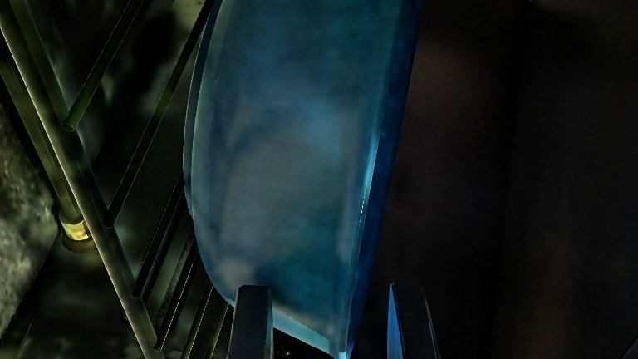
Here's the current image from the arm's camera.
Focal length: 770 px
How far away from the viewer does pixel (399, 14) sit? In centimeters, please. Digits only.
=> 13.4
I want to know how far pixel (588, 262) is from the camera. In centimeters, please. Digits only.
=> 14.6
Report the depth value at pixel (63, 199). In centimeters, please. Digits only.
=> 26.4
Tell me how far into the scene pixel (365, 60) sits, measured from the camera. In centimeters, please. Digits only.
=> 13.6
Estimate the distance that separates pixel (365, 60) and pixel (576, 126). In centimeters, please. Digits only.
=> 7.1
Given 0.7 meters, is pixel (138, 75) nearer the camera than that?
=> Yes.
